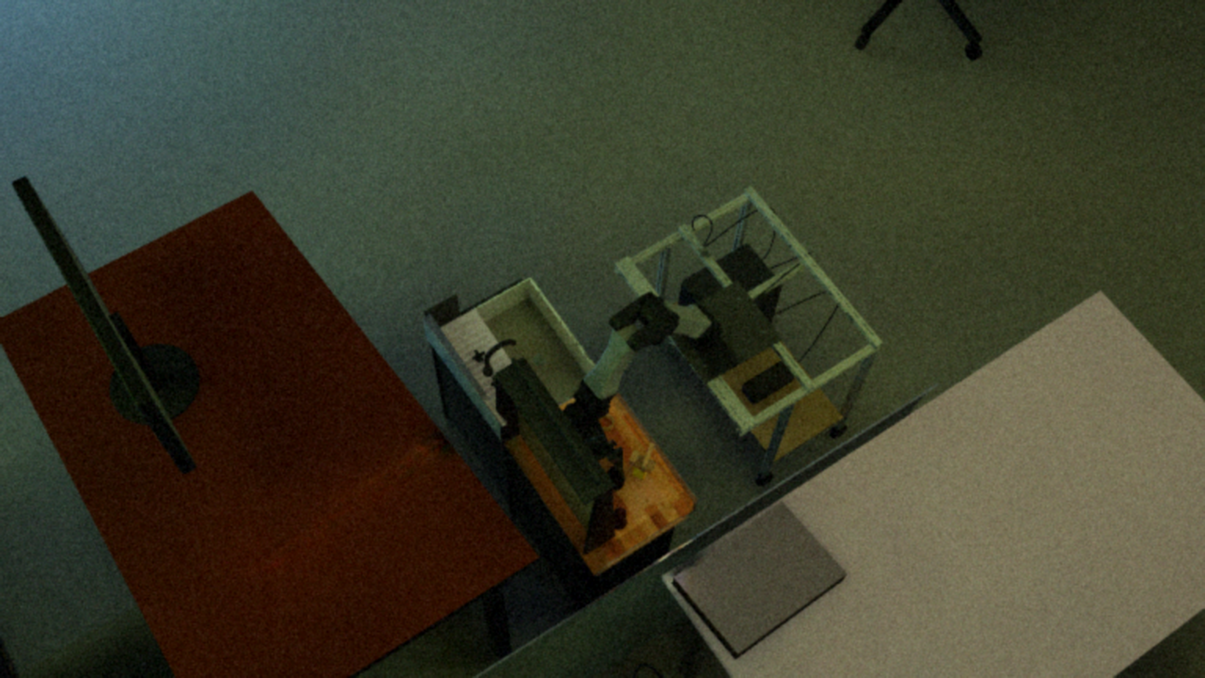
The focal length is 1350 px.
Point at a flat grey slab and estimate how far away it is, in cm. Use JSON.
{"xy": [775, 564], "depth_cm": 290.7}
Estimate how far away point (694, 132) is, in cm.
428.8
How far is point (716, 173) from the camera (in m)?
4.220
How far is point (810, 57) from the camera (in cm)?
443.7
